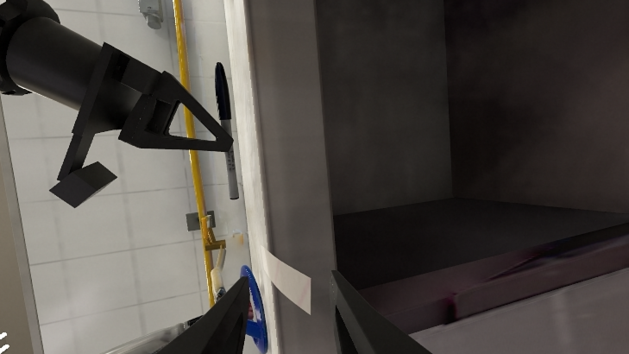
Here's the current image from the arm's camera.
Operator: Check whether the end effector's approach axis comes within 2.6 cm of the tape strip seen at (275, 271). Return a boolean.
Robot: true
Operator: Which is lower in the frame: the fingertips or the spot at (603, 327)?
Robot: the spot at (603, 327)
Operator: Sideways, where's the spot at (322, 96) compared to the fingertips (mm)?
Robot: 21 mm to the right
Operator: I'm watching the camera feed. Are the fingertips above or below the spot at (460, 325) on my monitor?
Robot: above
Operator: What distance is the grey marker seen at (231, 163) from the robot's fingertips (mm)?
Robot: 162 mm
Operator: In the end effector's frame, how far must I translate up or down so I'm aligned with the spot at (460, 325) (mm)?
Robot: 103 mm down
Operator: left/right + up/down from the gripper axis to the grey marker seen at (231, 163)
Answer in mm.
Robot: 63 mm to the left / 17 mm up
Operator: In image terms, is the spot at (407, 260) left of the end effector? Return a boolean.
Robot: false
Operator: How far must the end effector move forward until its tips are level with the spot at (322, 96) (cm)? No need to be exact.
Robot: 7 cm
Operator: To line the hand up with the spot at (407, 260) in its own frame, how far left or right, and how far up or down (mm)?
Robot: 188 mm to the right / 168 mm down
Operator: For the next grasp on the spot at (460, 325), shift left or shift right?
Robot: right
